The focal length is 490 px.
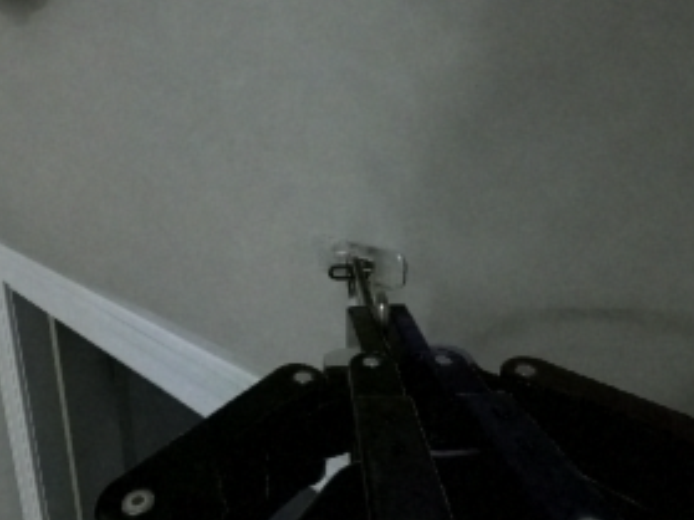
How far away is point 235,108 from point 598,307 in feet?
0.624

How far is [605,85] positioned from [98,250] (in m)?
0.368

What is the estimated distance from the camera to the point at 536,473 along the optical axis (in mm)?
85

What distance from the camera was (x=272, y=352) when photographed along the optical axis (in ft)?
0.904

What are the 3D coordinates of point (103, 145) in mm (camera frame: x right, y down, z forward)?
(-188, -87, 341)

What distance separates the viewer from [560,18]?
15.9 centimetres

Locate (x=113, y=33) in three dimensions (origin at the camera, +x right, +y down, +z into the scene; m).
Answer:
(-0.162, -0.153, 0.305)

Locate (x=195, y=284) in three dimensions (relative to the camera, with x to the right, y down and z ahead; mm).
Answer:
(-104, 15, 307)

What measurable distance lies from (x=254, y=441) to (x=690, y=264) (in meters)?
0.135

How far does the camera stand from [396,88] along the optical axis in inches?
7.69

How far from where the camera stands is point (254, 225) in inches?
10.27

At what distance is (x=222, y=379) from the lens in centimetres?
29.4

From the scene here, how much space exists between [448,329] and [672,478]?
0.100m

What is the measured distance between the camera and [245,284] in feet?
0.909

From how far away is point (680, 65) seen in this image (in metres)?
0.145

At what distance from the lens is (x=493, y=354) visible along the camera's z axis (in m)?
0.197
